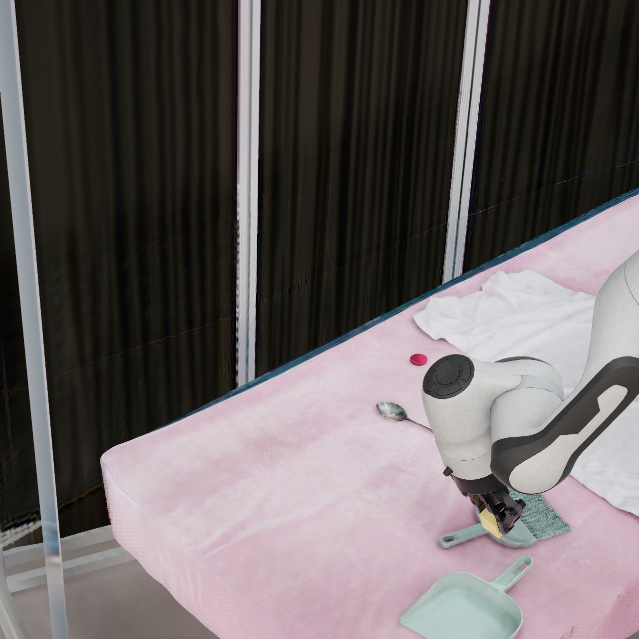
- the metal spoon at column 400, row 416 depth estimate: 2.8 m
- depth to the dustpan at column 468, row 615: 2.5 m
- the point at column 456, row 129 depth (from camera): 3.4 m
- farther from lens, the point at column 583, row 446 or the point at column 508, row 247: The point at column 508, row 247
